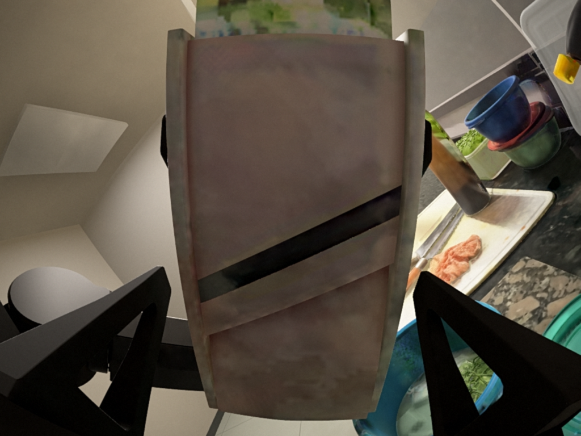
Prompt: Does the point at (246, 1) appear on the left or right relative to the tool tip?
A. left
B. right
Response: A.

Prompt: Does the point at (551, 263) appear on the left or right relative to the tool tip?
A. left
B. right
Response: B.

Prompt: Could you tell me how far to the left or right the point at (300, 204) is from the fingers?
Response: right 3 mm

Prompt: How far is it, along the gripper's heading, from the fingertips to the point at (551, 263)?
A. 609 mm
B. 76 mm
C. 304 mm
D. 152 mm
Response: D.

